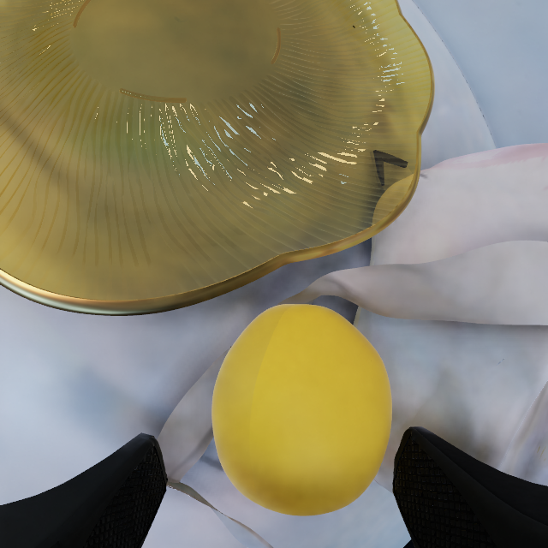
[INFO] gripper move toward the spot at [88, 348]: 0.071 m to the left, then 0.029 m up, then 0.018 m forward
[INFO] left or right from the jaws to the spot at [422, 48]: Right
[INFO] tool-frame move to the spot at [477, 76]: 0.232 m to the right, then 0.270 m up, then 0.155 m forward
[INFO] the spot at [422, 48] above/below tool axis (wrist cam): 0.180 m up
